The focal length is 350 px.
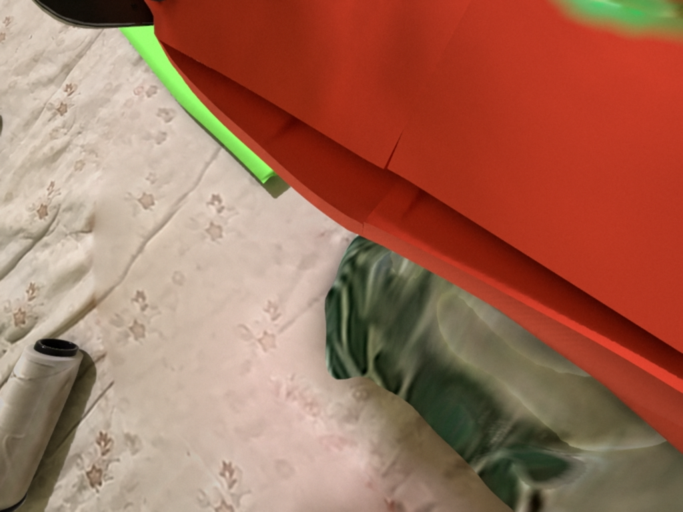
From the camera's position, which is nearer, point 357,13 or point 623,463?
point 357,13

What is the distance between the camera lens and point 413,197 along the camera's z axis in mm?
99

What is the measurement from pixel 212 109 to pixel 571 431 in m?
0.21

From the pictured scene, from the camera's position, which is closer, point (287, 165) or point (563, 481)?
point (287, 165)

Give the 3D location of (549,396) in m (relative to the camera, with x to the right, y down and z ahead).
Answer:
(0.100, 0.067, 0.167)

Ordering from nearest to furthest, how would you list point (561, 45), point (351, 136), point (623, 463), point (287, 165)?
1. point (561, 45)
2. point (351, 136)
3. point (287, 165)
4. point (623, 463)

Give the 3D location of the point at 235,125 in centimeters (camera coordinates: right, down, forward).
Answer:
(-3.3, -4.1, 10.9)

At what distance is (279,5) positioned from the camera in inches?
3.28

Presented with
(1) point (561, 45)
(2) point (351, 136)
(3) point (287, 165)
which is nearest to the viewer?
(1) point (561, 45)

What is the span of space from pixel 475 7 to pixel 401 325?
0.17 meters

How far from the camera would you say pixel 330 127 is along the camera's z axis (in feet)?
0.28

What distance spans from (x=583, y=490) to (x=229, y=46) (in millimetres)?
238

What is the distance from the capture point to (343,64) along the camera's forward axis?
77mm

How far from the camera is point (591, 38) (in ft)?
0.20

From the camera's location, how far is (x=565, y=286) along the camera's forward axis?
89mm

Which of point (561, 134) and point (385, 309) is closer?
point (561, 134)

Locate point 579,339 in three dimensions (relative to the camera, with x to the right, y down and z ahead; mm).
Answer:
(58, 20, 85)

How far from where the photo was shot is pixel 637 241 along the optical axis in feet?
0.23

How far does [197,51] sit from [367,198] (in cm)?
6.8

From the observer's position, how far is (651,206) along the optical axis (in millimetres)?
66

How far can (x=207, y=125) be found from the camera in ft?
0.95

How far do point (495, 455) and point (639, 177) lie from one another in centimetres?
17.8
